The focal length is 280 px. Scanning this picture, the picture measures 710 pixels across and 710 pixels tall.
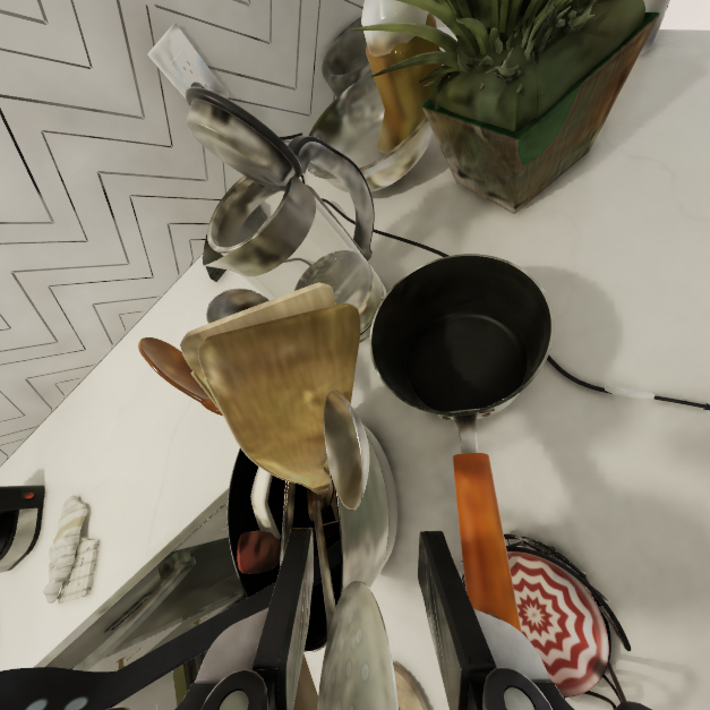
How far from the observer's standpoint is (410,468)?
35.6 cm

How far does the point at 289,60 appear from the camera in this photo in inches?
24.73

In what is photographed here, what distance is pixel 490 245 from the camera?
41.1 cm

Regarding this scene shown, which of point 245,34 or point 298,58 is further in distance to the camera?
point 298,58

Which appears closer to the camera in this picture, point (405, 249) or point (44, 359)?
point (405, 249)

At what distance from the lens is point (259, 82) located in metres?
0.627

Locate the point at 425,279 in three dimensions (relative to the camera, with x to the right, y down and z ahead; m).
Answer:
(0.084, -0.090, 0.331)

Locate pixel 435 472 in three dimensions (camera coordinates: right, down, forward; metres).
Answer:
(0.099, 0.143, 0.341)

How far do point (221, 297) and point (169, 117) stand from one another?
0.634 meters

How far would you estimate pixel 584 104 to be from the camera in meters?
0.308

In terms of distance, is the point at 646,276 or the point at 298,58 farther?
the point at 298,58

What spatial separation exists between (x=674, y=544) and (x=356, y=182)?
0.486 meters

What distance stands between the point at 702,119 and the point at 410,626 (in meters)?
0.691

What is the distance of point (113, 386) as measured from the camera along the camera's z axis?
2.527 feet

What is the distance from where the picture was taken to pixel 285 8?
57.3cm

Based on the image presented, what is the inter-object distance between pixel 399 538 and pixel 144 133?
886mm

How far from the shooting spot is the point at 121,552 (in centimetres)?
53.7

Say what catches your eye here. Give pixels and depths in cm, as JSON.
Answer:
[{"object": "white cloth", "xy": [71, 521], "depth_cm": 60.3}, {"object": "silver utensil", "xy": [359, 646], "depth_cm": 11.4}, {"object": "metal ladle", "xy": [343, 458], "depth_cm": 18.1}, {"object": "potted plant", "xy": [521, 123], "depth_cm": 29.5}, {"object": "wooden spatula", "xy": [311, 357], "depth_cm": 16.4}, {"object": "small pot", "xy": [461, 347], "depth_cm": 37.5}]
